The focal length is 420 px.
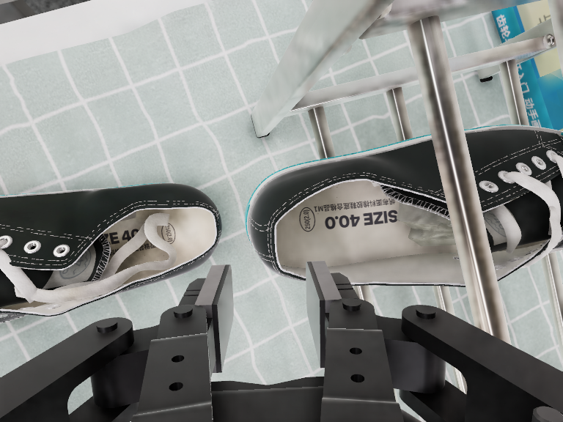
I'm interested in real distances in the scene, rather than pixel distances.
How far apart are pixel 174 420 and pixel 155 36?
33.2 cm

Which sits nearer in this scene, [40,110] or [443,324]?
[443,324]

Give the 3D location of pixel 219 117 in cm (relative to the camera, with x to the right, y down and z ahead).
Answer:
(-5.1, -7.7, 34.5)

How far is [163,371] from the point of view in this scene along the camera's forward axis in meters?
0.079

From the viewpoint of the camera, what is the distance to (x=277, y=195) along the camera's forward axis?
0.227 meters

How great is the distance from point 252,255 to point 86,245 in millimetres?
137

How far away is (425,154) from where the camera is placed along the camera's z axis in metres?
0.259

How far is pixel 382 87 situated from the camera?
0.287 meters

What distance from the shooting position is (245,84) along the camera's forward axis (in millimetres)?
351

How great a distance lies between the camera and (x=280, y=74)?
8.79 inches

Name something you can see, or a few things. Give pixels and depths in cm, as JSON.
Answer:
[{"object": "metal shoe rack", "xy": [290, 82], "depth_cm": 20.9}]

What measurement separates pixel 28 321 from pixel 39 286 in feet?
0.261

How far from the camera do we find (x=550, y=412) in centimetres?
7.3

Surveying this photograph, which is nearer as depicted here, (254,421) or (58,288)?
(254,421)

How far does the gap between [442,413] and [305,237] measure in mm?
174

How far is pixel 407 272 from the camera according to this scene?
9.67 inches

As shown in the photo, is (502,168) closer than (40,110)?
Yes

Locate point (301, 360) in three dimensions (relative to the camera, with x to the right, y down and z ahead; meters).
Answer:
(0.018, 0.132, 0.370)
